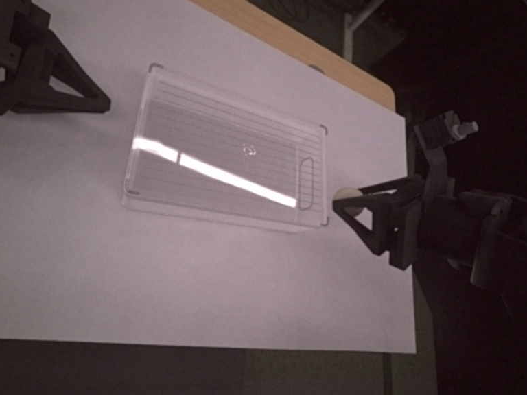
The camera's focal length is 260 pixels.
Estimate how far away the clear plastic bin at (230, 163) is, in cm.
33.6
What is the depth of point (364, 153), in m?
0.54
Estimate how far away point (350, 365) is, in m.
1.20
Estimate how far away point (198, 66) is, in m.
0.41
